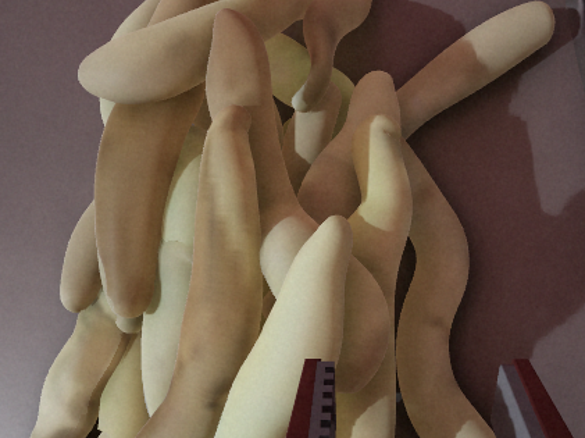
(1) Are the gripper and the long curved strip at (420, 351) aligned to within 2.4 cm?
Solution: Nope.
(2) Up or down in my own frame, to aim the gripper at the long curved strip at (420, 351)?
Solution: down
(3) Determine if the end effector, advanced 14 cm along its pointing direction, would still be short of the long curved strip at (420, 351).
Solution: Nope.
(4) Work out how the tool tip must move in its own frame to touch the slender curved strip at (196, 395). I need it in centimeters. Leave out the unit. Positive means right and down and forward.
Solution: (-7.2, 4.1, 4.2)
